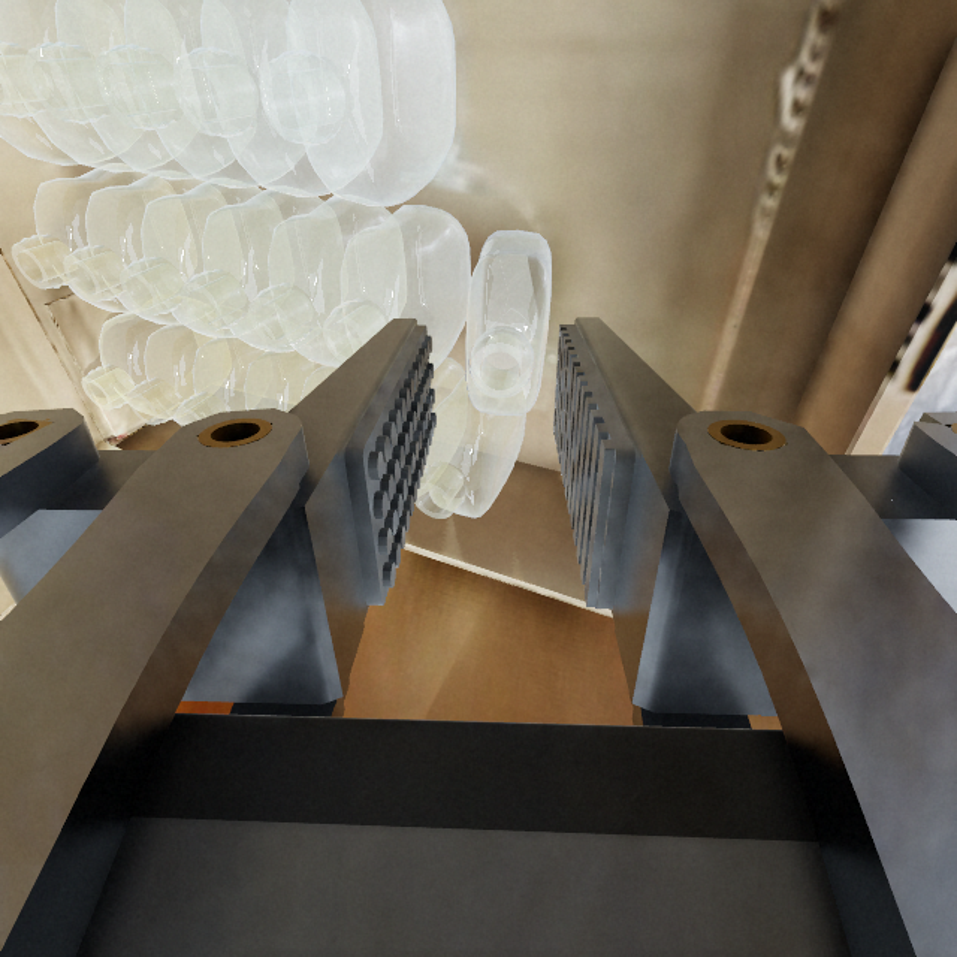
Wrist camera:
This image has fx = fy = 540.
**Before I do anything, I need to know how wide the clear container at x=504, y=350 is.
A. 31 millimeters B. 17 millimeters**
B

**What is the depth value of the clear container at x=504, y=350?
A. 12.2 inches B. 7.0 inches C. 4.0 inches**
C

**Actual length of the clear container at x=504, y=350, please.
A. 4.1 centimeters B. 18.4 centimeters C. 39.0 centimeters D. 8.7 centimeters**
A

